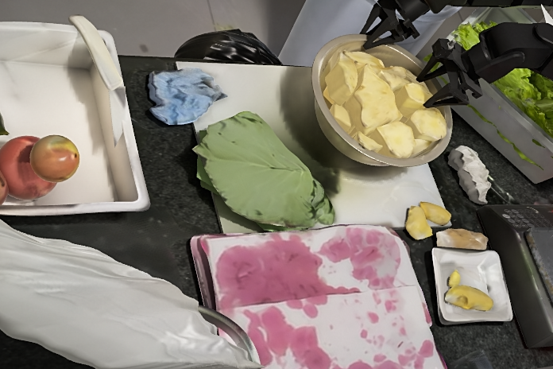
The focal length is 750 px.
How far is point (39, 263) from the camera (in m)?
1.028
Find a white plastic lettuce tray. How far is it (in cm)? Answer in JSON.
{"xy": [512, 115], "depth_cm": 152.8}
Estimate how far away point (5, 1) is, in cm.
260.4
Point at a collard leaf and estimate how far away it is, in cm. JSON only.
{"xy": [252, 145], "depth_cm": 136.3}
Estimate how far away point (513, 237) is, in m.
1.434
